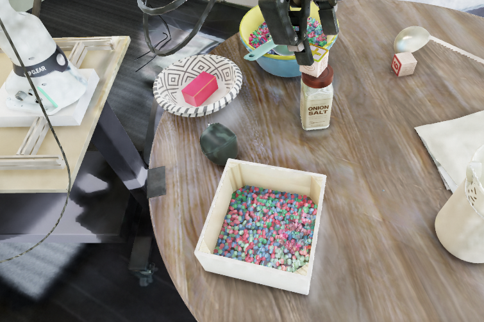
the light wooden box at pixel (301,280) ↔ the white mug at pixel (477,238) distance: 7.7 inches
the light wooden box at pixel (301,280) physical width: 5.2 inches
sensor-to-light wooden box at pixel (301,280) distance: 14.5 inches
